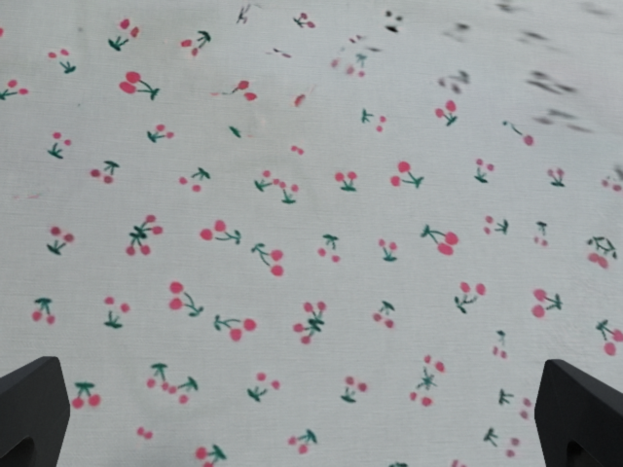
Quick check: how far is the spot at pixel <46, 388> from the spot at pixel <33, 449>, in centimeters?
1.0
Camera-to-spot at pixel <585, 377> range, in centimeters?
10.2
Give me the depth of the spot at pixel <46, 388>. Measure in centimeters.
10.8
how far is the spot at pixel <545, 397> from the spot at pixel <585, 377> in real life
Measure in centimeters.
1.3
18 centimetres: is the spot at pixel <545, 397> farther than that from the camera?
no
Checking: how far is the spot at pixel <578, 373> from the spot at pixel <47, 421>, in centimeters?
9.2
